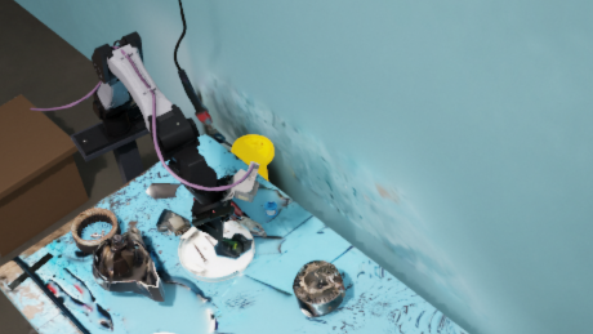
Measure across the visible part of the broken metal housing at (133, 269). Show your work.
Actual size ≈ 12.2 cm
Edges: (98, 283), (153, 262)
Size in pixels = sqrt((153 - 98)^2 + (283 - 262)^2) = 59 px
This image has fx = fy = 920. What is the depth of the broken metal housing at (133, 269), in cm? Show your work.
Distance from the camera = focal length * actual size / size in pixels = 920 * 12.2 / 59 = 190.2 cm
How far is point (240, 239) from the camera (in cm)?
202.3
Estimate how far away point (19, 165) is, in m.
2.430
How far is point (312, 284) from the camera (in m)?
1.927
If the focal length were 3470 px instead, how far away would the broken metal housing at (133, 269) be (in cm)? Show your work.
Distance from the camera = focal length * actual size / size in pixels = 3470 * 12.2 / 59 = 717.5 cm
